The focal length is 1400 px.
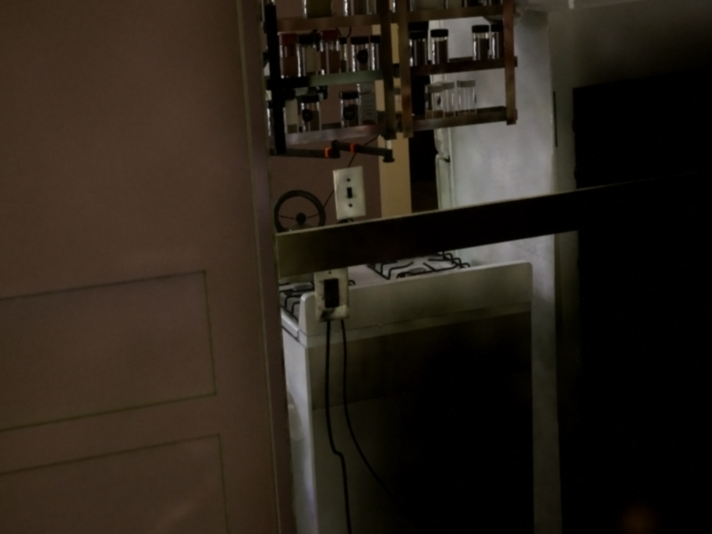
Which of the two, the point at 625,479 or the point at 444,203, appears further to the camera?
the point at 444,203

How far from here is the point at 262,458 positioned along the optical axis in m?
3.138

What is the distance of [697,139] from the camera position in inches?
141.34

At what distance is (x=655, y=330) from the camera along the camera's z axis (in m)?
3.706

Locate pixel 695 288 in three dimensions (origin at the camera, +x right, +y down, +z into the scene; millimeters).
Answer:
(904, 58, 3718)

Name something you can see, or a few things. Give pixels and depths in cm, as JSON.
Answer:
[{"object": "spice jar", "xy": [309, 116], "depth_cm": 319.4}, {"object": "socket", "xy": [337, 280], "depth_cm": 326.7}]

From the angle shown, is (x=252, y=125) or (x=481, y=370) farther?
(x=481, y=370)

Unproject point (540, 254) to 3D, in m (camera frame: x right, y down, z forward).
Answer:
(0.481, -0.033, 3.650)

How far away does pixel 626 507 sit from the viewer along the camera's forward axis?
3832 mm

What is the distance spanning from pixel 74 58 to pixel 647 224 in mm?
1584

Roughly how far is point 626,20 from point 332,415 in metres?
1.218

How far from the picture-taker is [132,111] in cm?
285.7

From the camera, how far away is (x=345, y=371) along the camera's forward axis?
3337mm

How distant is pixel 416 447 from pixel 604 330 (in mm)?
587

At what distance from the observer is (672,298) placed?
12.138ft

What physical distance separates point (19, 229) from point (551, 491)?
68.25 inches

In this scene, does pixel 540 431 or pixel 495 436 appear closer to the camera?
pixel 495 436

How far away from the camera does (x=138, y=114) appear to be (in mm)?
2862
